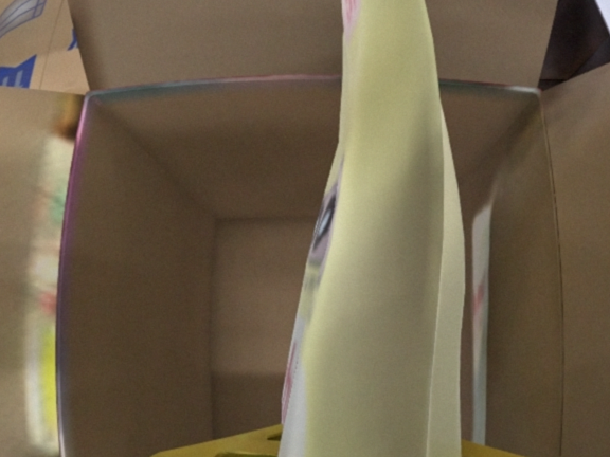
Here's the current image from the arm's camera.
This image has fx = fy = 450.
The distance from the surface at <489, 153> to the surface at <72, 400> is 20.6 centimeters.
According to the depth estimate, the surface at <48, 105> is 14.9 centimeters from the camera.
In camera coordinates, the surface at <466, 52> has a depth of 14.0 centimeters.
